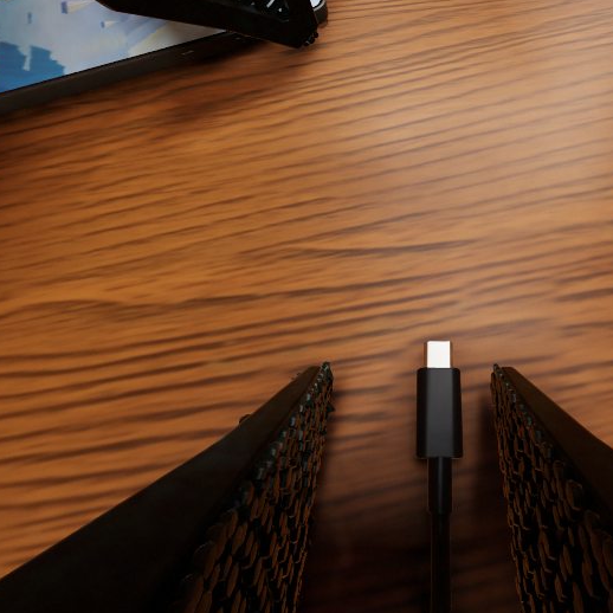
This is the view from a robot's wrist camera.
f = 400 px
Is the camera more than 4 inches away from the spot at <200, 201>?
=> yes
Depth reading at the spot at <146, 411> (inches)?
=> approx. 5.2 inches
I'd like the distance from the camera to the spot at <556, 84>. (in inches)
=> approx. 5.3 inches
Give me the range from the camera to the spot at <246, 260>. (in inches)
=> approx. 5.6 inches
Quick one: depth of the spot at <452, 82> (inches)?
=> approx. 5.8 inches
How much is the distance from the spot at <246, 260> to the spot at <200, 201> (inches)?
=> approx. 1.2 inches
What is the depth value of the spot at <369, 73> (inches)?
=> approx. 6.3 inches
